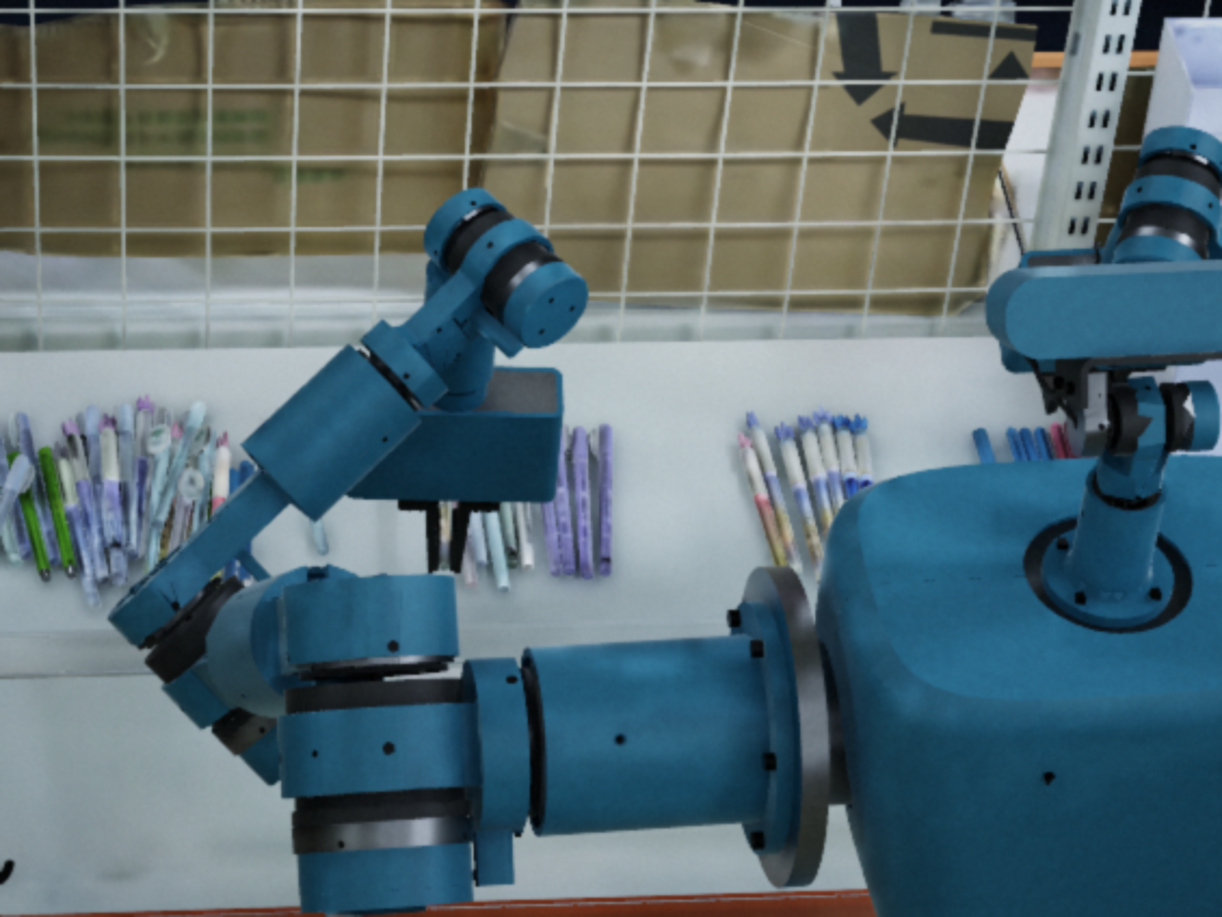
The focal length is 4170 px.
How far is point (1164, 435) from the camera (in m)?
2.153
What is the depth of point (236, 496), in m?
2.585
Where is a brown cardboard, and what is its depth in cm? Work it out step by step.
Position in the image: (771, 42)
Edge pixels: (738, 46), (819, 46)
Size in the image = 819 - 738 = 81 px
Actual size: about 5.9 cm
Distance = focal length * actual size / size in the image = 4170 * 5.9 / 81 = 303.7 cm
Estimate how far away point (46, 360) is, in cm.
303.7
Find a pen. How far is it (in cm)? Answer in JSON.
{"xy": [61, 474], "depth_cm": 293.2}
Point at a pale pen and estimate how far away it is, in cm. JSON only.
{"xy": [122, 418], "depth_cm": 297.7}
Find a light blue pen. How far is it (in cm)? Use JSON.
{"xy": [195, 420], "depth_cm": 298.2}
